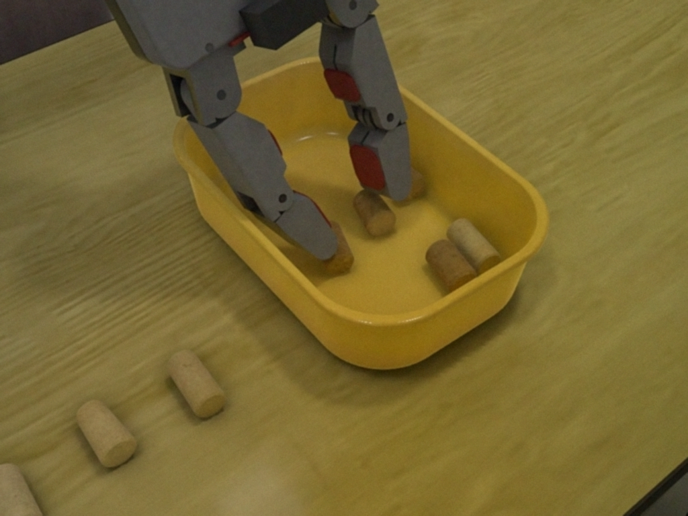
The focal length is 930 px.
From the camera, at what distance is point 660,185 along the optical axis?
27.18 inches

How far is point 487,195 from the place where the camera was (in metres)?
0.624

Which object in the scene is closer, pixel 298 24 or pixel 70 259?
pixel 298 24

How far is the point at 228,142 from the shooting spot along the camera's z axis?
53.4 cm

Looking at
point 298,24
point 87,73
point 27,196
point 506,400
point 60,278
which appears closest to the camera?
point 298,24

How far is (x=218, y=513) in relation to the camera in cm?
50.7

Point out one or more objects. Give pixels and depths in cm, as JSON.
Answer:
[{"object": "brown cork", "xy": [438, 256], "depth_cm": 61.0}, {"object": "light beige cork", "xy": [113, 437], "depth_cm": 51.4}]

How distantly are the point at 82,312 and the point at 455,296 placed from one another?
0.244 metres

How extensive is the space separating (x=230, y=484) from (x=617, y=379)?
241 mm

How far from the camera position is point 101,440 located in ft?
1.688

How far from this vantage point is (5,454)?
0.531 meters

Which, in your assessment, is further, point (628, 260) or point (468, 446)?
point (628, 260)

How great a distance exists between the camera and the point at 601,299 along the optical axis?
0.613 metres

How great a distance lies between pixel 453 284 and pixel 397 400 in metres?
0.088

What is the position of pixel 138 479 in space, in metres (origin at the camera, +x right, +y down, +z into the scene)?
(-0.115, 0.124, 0.521)

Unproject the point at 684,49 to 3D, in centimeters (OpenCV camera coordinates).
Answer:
(29.6, -18.1, 81.0)

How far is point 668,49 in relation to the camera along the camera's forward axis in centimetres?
81.0

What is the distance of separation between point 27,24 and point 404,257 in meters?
0.461
